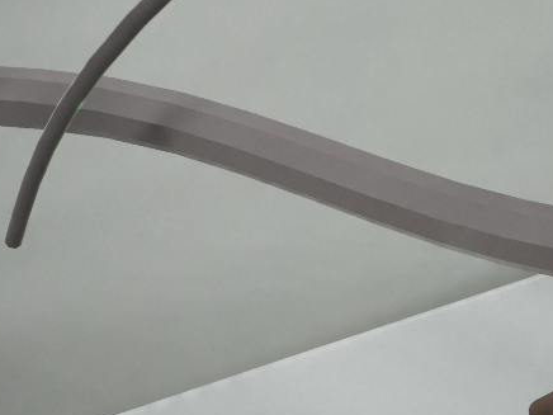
Estimate depth: point <539, 387>. Roughly is fine.
Answer:
Maybe 27 centimeters.
Could you estimate how far point <417, 199> is from the camera? Roughly is fine.
Answer:
Maybe 25 centimeters.
Let me know whether point <462, 363> is farther from the camera than 20 centimeters.
Answer:
yes
Point <402, 226> — depth? Roughly is fine.
Answer:
Roughly 25 centimeters.
